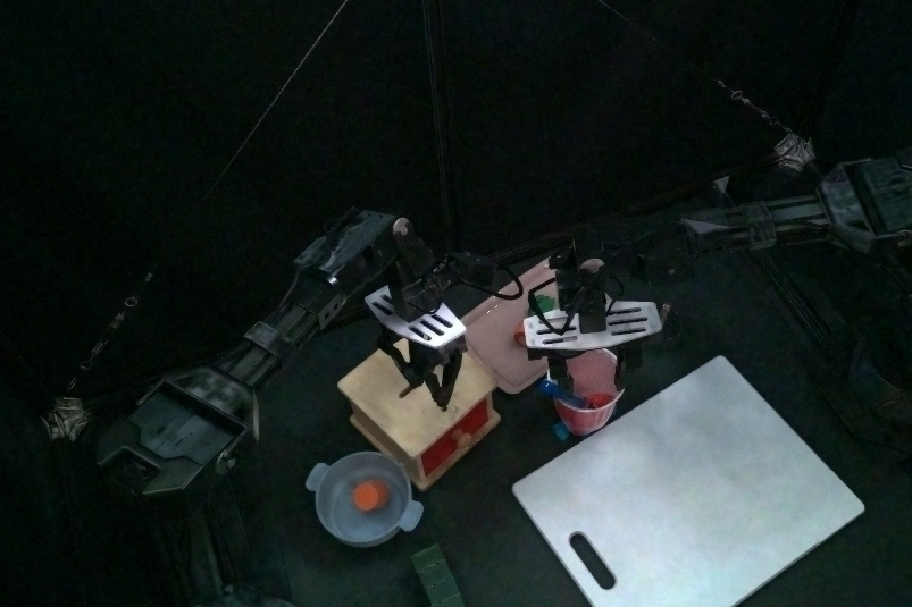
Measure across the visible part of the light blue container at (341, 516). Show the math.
True size ≈ 12.0 cm
Opposite edges: (318, 517), (408, 478)
Size in the image = √((408 - 318)² + (517 - 478)²) = 98 px
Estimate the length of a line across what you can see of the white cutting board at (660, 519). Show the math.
True size ≈ 36.2 cm
Opposite edges: (574, 580), (792, 427)
Size in the image = √((792 - 574)² + (580 - 427)²) = 266 px
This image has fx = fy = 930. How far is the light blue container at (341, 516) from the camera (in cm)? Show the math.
Depth = focal length · true size / size in the image = 930 · 12.0 / 98 = 113.9 cm
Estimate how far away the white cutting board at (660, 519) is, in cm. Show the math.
Depth = focal length · true size / size in the image = 930 · 36.2 / 266 = 126.6 cm
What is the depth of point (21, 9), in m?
0.84
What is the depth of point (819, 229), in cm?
92.9
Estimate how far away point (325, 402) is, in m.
1.30
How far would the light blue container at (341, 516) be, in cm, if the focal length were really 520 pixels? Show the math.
Depth = focal length · true size / size in the image = 520 · 12.0 / 98 = 63.7 cm
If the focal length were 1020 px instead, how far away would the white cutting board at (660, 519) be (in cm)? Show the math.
Depth = focal length · true size / size in the image = 1020 · 36.2 / 266 = 138.8 cm
